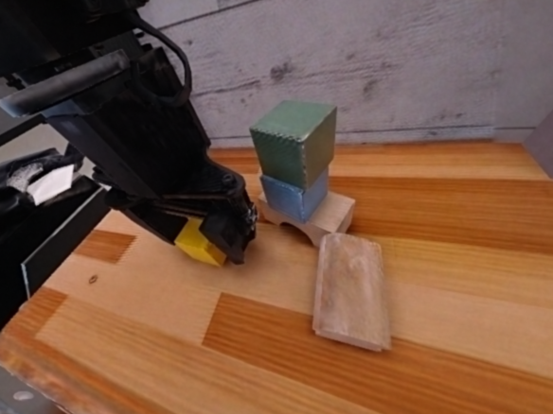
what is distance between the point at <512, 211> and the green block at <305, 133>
6.2 inches
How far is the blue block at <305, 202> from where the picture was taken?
4.1 inches
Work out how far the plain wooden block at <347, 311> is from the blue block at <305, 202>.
2.1 inches
